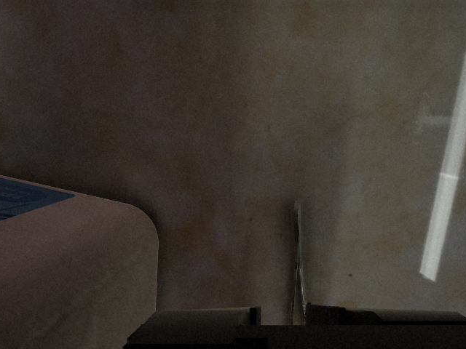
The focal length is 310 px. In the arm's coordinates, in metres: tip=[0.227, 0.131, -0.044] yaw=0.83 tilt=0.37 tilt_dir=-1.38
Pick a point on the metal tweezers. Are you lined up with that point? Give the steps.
Metal tweezers: at (296, 238)
Where the gripper would land: (294, 267)
Gap right in the picture ≈ 0.002 m
Gap up in the picture ≈ 0.023 m
Picture right, in the arm's axes = (cos(yaw), sin(yaw)) = (cos(0.83), sin(0.83)) = (0.675, 0.738)
Picture up, in the arm's axes = (-sin(yaw), cos(yaw)) = (-0.738, 0.675)
Move = gap right × picture right + gap up × picture up = 0.002 × (0.675, 0.738) + 0.023 × (-0.738, 0.675) = (-0.016, 0.017) m
Target = tip + move = (0.227, 0.131) + (-0.016, 0.017) = (0.211, 0.148) m
Distance to move = √((-0.016)² + 0.017²) = 0.023 m
Lined up (within 0.02 m)? 0.023 ≥ 0.02, so no
